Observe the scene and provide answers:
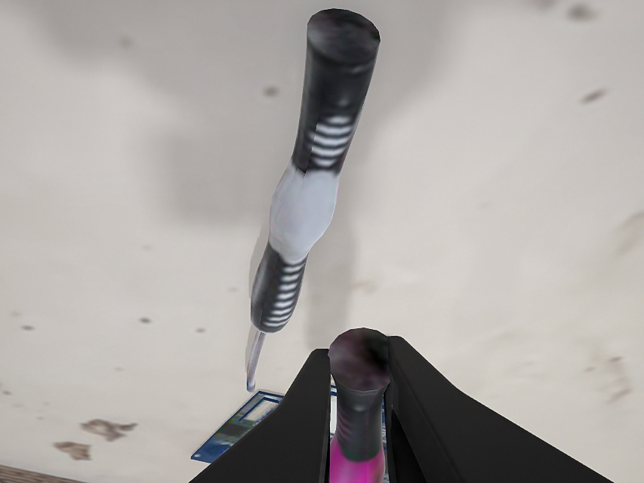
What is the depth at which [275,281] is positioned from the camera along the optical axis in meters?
0.20

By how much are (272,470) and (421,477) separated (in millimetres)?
49

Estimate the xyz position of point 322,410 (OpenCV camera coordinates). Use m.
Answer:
(0.000, 0.025, 0.122)

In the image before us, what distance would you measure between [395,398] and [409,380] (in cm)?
1.3

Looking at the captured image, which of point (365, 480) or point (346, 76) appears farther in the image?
point (365, 480)

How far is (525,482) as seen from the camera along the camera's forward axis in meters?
0.09

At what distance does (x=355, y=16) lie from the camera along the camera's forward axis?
0.15m

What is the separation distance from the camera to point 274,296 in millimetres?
201

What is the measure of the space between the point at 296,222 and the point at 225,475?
0.273ft

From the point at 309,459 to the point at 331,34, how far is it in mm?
76

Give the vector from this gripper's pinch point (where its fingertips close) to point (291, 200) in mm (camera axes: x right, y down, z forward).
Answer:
(-13, -34, 13)

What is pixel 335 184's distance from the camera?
0.17 metres

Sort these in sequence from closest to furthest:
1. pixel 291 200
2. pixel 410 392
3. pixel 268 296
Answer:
pixel 410 392 < pixel 291 200 < pixel 268 296

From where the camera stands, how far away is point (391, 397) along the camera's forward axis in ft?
0.48

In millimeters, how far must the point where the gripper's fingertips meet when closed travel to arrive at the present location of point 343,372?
12

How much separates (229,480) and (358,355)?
57 mm

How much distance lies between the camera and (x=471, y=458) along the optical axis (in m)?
0.10

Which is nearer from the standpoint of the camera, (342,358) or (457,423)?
(457,423)

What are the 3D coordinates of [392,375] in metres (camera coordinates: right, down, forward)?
(0.012, 0.024, 0.144)

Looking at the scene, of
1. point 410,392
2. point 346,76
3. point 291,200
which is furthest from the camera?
point 291,200

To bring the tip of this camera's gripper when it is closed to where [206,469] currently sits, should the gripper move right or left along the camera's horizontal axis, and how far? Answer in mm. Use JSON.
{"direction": "left", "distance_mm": 21}

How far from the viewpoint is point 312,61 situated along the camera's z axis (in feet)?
0.48

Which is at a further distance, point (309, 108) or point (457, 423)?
point (309, 108)

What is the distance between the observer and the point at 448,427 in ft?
0.35

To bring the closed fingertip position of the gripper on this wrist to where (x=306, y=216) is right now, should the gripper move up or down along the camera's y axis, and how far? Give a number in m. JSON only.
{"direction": "up", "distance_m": 0.030}

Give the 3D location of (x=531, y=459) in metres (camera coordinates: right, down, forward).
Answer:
(0.025, 0.026, 0.097)

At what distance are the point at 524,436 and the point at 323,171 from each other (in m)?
0.08
